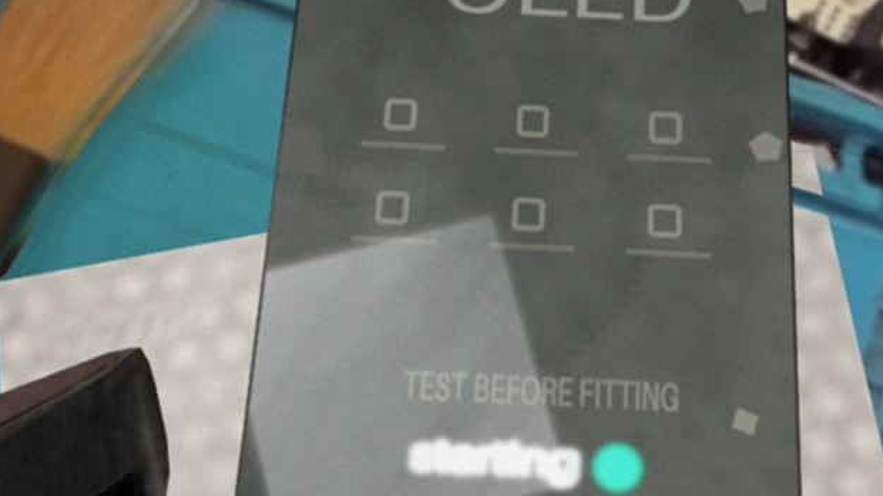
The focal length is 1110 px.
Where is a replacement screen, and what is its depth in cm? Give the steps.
Location: (557, 361)
Opposite edges: (267, 254), (790, 254)
Size in the image = 790 - 267 = 523 px
Physical size ≈ 7.3 cm
Distance from the camera = focal length · physical size / size in the image = 1110 · 7.3 / 523 = 15.5 cm
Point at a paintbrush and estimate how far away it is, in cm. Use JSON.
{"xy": [84, 32], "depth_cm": 25.0}
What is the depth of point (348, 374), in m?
0.15
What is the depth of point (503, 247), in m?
0.15
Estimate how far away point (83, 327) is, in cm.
23.5
